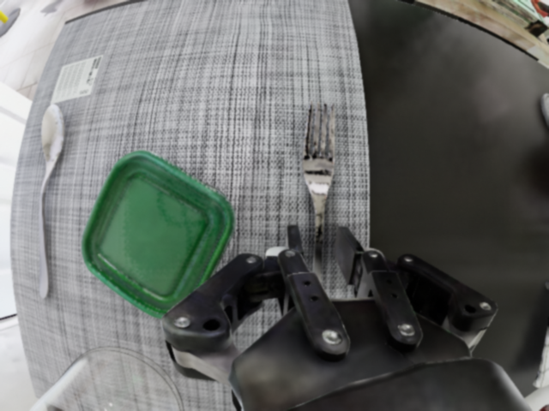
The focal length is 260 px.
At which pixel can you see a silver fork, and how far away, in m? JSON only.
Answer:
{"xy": [311, 167], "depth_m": 0.179}

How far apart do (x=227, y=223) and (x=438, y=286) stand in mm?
112

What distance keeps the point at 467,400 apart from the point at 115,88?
0.270 meters

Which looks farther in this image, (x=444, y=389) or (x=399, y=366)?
(x=399, y=366)

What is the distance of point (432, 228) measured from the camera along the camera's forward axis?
183 millimetres

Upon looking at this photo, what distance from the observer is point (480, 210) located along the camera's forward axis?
18.6 cm

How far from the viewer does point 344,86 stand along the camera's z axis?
0.188 meters

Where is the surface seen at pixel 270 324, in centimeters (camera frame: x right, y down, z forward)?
(-0.3, 8.3, 17.1)

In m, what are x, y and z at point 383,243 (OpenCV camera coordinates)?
(0.080, 0.028, 0.181)

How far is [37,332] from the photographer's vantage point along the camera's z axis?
0.524 ft

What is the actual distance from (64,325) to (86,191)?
0.124 m

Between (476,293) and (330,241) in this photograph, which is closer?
(476,293)

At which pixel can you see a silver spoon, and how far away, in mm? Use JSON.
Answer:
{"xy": [51, 122], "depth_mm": 170}

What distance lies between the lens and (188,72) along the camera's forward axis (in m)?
0.187

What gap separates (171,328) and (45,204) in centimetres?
20.6

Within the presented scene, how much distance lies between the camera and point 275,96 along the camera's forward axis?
18.6cm

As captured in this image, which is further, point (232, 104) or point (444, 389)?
point (232, 104)

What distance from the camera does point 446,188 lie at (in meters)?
0.187

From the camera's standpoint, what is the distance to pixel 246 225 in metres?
0.177
